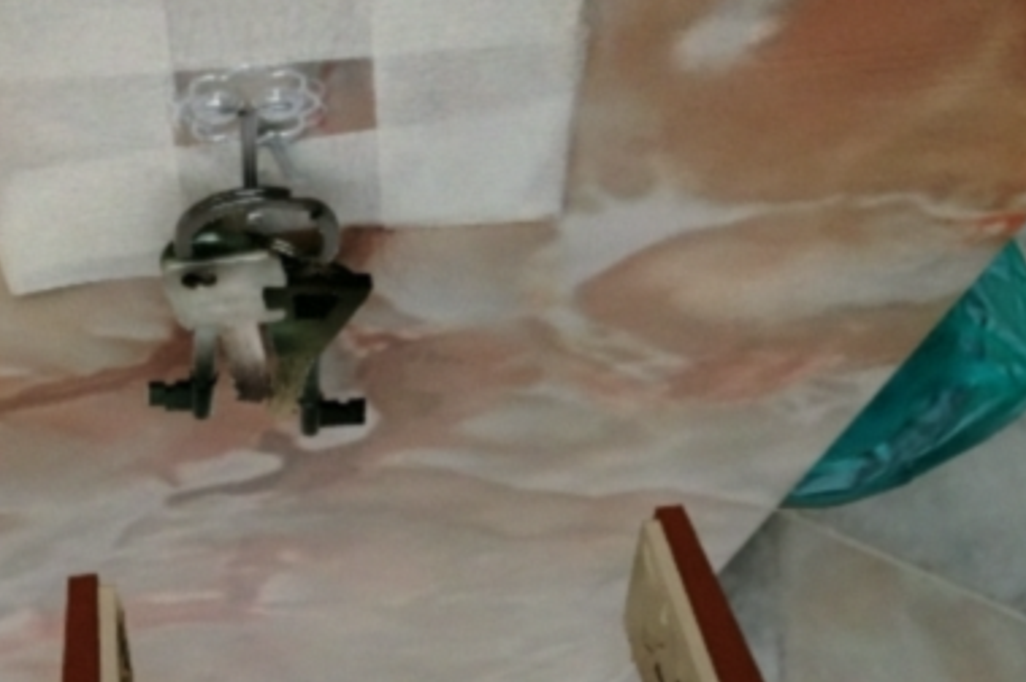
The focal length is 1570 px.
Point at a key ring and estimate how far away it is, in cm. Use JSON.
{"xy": [204, 271], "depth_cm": 29.1}
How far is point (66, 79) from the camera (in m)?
0.248
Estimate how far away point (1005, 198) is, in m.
0.331
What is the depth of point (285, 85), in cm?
25.7
